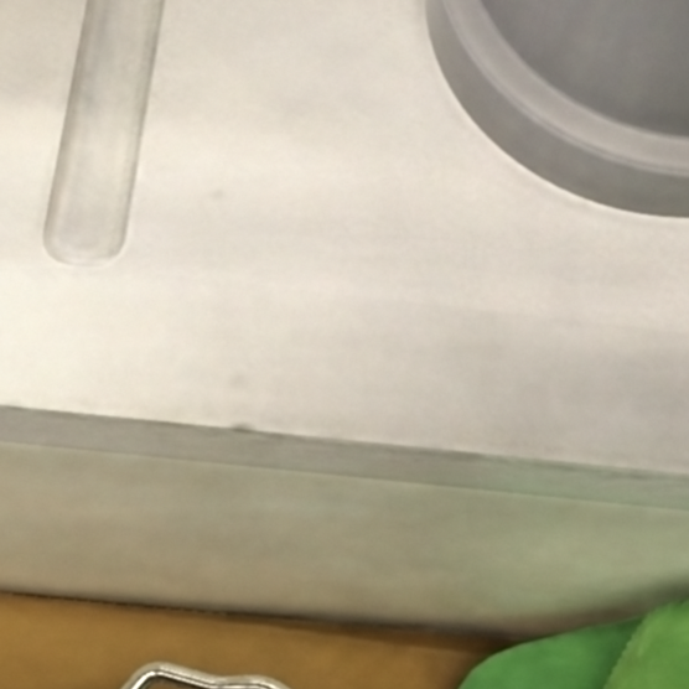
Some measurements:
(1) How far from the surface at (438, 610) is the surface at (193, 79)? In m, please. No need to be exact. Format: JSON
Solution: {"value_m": 0.10}
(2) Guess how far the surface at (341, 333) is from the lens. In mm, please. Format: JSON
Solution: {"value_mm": 117}
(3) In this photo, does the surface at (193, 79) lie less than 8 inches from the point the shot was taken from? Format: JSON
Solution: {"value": true}
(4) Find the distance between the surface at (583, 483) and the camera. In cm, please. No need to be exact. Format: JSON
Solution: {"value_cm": 12}
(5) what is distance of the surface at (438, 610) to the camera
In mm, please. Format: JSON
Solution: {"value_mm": 196}
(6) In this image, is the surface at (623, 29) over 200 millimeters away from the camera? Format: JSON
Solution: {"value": false}
